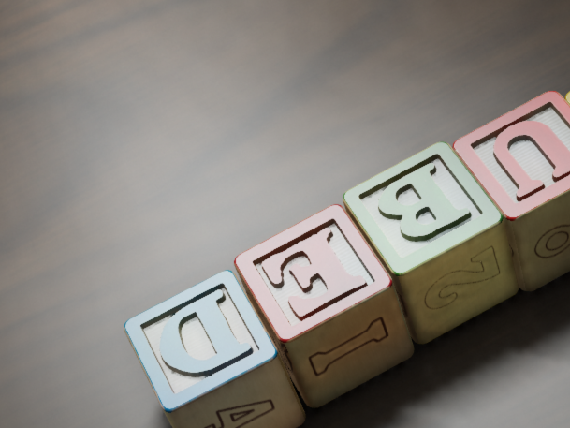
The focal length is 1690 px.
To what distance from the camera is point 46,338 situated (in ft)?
1.460

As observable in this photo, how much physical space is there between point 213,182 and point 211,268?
0.029 m

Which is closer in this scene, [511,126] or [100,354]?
[511,126]

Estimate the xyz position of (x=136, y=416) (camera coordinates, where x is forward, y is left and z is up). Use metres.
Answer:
(0.423, 0.037, -0.051)

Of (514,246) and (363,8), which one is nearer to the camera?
(514,246)

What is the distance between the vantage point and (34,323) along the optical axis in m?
0.449

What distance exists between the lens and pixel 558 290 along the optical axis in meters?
0.417

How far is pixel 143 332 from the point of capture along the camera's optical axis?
1.312 ft

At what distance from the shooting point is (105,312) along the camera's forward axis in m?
0.446

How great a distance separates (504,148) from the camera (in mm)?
408

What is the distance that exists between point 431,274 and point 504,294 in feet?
0.090

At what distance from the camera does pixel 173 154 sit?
0.474m

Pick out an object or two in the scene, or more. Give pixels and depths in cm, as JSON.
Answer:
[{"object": "alphabet block", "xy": [242, 376], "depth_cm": 38.6}]

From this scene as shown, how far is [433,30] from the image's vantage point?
1.574 feet

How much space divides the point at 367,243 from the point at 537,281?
4.6 cm

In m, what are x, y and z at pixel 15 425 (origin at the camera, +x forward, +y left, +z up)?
(0.430, 0.069, -0.054)

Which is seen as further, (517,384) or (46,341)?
(46,341)

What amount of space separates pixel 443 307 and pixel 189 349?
0.205 ft
